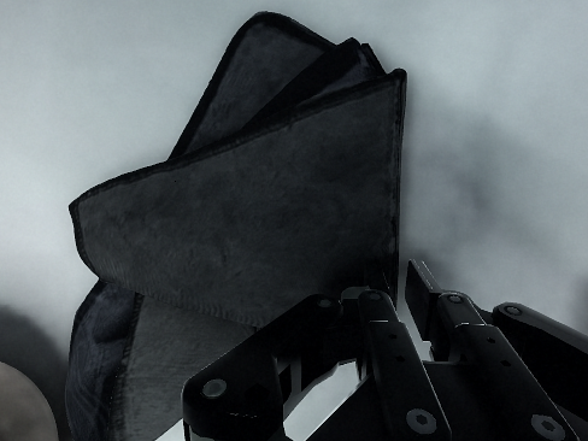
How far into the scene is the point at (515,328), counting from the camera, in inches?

4.0

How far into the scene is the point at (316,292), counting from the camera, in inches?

6.4

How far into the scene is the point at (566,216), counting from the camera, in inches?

6.7

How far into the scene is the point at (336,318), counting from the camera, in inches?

4.4

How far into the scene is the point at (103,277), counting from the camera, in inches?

7.1

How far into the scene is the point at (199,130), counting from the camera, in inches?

8.0

